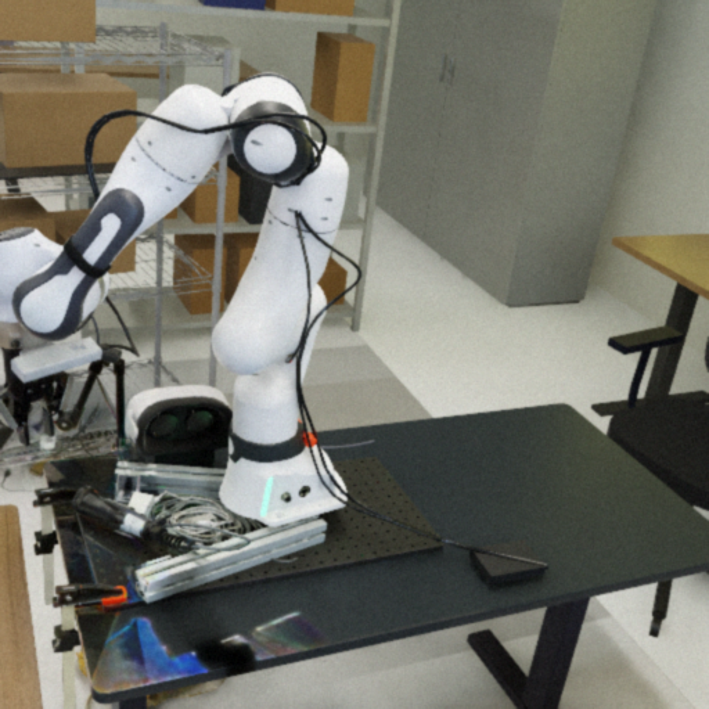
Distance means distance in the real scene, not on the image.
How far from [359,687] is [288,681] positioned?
178 mm

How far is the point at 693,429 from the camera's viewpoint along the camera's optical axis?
2.753 m

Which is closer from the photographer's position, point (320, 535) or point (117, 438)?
point (320, 535)

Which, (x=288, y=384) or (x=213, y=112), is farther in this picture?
(x=288, y=384)

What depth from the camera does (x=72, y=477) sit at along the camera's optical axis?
1717mm

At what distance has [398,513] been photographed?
1719 mm

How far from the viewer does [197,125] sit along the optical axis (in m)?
1.242

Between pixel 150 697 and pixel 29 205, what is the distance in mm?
1486

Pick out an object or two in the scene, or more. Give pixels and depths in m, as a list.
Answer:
- headset (172,414): 1.688 m

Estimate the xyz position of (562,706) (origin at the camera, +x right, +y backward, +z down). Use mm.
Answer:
(529, -2336, 894)

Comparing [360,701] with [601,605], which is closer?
[360,701]

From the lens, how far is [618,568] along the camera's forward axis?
5.483 ft

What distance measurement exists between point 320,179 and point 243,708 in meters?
1.449

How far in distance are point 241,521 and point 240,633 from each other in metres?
0.260

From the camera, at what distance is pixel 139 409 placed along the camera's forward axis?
165.8 centimetres

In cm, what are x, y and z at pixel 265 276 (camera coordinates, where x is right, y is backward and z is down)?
(-13.3, -137.1, -11.6)

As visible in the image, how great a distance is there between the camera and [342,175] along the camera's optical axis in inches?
51.87

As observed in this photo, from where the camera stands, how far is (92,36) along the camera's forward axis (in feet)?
8.374
